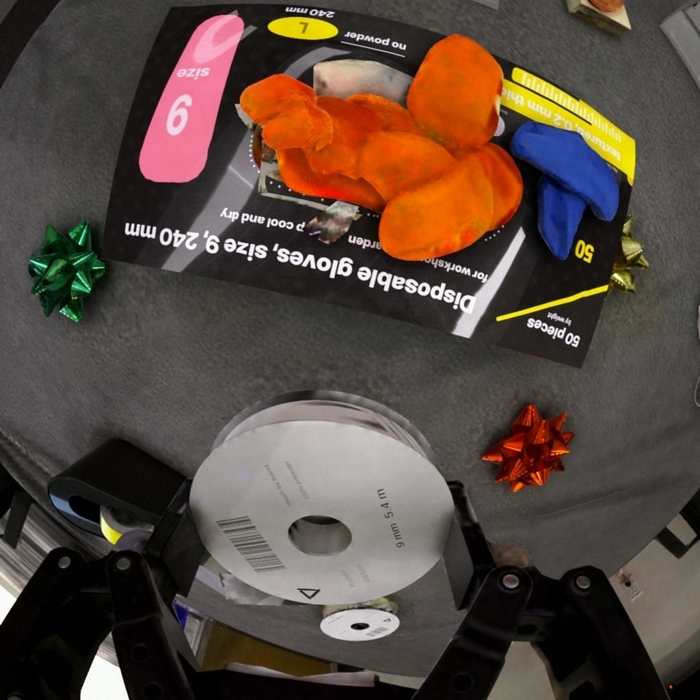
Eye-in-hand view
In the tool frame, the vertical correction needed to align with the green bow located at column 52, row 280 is 0.078 metres up.
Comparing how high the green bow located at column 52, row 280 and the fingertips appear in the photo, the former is higher.
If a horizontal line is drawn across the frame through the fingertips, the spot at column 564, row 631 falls below it.
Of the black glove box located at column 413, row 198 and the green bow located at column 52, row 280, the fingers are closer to the black glove box.
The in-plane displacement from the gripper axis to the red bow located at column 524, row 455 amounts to 0.133 metres to the right and 0.052 metres down.
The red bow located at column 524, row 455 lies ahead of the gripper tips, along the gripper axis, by 0.085 metres.
